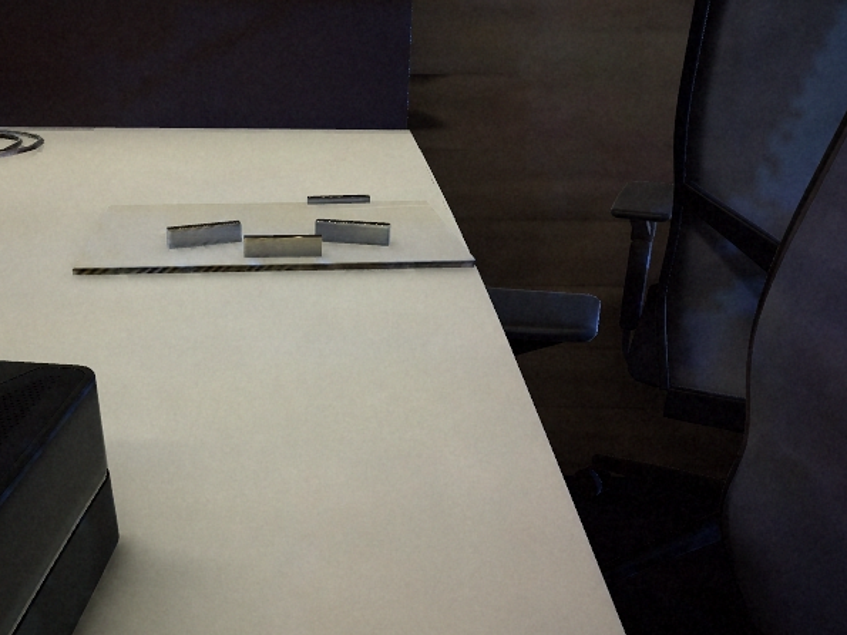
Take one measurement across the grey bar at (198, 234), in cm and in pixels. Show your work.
Real size ≈ 6.0 cm
Edges: (166, 238), (241, 230)
Apparent size = √((241 − 166)² + (238 − 230)²) = 75 px
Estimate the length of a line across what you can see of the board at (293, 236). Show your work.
Real size ≈ 29.6 cm
Edges: (89, 240), (452, 233)
Apparent size = √((452 − 89)² + (240 − 233)²) = 363 px
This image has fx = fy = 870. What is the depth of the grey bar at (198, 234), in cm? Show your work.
Distance = focal length × real size ÷ apparent size = 870 × 6.0 ÷ 75 = 69.6 cm
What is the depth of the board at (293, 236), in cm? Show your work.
Distance = focal length × real size ÷ apparent size = 870 × 29.6 ÷ 363 = 70.9 cm
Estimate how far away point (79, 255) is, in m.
0.683
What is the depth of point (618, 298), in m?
1.664
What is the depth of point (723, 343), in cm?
118.9
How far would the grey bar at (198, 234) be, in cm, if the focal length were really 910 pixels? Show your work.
Distance = focal length × real size ÷ apparent size = 910 × 6.0 ÷ 75 = 72.8 cm
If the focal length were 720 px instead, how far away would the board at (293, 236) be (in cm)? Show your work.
Distance = focal length × real size ÷ apparent size = 720 × 29.6 ÷ 363 = 58.7 cm
